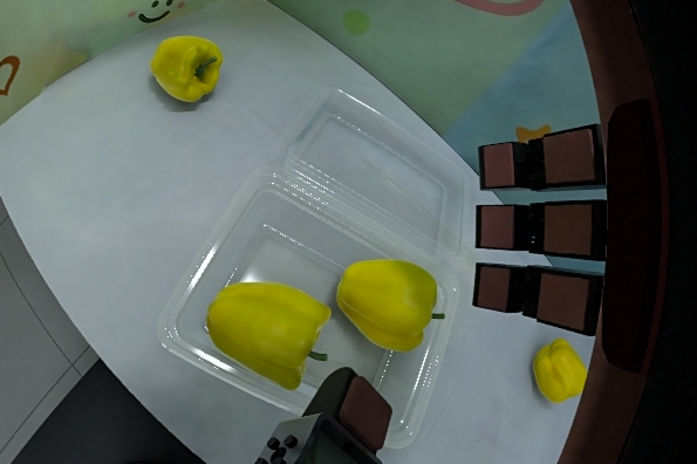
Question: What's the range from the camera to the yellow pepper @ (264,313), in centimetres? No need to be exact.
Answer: 21 centimetres

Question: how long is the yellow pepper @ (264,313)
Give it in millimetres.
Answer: 96 millimetres

